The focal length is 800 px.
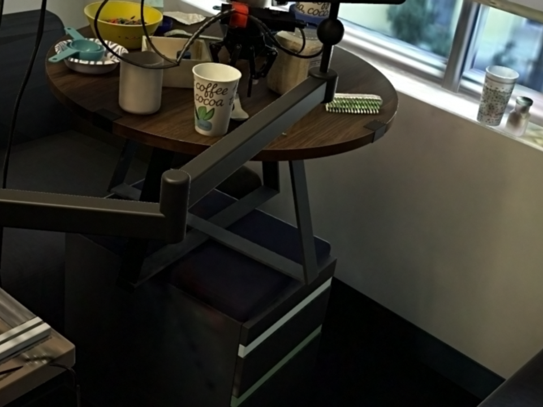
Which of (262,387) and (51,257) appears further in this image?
(51,257)

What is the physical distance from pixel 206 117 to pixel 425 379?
4.845 ft

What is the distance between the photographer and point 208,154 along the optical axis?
71.4 centimetres

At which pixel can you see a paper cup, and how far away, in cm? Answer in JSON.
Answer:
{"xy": [496, 98], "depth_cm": 217.8}

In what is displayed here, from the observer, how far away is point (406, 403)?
2.465 metres

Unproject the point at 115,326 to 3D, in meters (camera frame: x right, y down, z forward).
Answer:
(-0.394, 0.310, 2.008)

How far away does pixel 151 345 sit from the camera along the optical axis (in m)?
1.949

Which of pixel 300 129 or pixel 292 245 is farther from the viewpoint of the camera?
pixel 292 245

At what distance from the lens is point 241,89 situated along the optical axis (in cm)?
168.1

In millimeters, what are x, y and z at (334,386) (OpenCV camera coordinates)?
(197, 573, 2489)

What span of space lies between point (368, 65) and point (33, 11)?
1460 mm

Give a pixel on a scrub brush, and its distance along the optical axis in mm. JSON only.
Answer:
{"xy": [362, 100], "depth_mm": 1647}

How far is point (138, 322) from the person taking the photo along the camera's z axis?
6.389 ft

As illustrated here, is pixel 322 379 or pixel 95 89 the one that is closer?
pixel 95 89

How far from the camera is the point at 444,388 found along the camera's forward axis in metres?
2.551

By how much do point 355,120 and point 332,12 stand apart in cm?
73.6

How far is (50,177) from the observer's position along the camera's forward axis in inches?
100.60

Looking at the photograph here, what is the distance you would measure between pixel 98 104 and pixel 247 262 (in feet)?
1.842

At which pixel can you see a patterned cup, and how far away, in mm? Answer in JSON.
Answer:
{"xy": [210, 122], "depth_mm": 1447}

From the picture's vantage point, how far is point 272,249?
194.6cm

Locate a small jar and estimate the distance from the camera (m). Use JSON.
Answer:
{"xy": [516, 116], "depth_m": 2.170}
